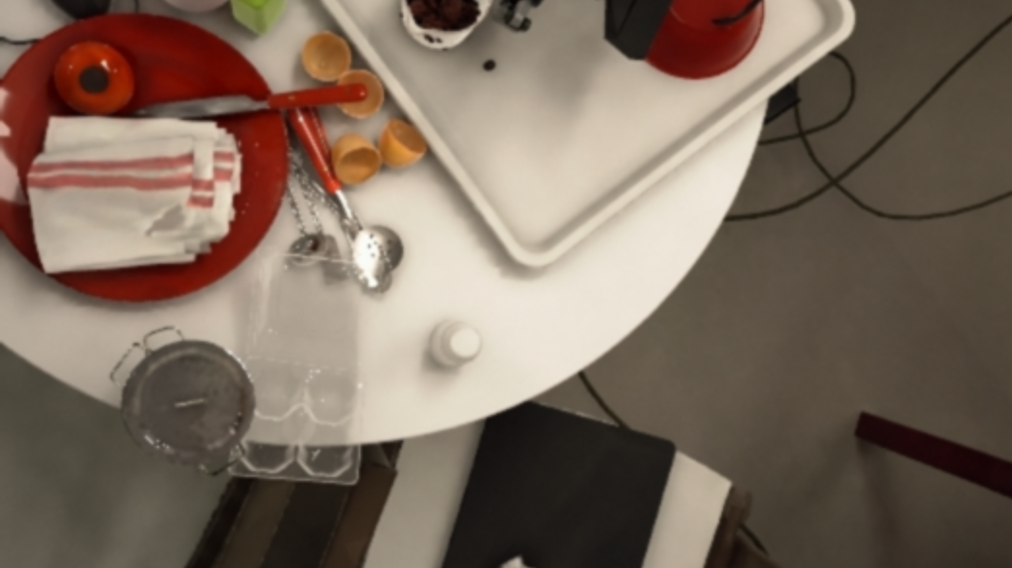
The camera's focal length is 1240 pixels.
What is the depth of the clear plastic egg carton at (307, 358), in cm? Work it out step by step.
Actual span ≈ 20.0 cm
Opposite edges: (293, 478), (320, 252)
Apparent span = √((320 - 293)² + (478 - 252)²) = 228 px
Distance from the camera = focal length · actual span / apparent span = 1240 · 20.0 / 228 = 108.8 cm
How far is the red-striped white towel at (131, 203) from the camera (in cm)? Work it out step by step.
Actual span ≈ 16.1 cm
Opposite edges: (31, 212), (232, 195)
Apparent span = √((232 - 31)² + (212 - 195)²) = 202 px
Distance from the camera = focal length · actual span / apparent span = 1240 · 16.1 / 202 = 98.8 cm
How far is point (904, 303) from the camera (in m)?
2.123
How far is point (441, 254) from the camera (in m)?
1.187
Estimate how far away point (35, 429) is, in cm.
141.6
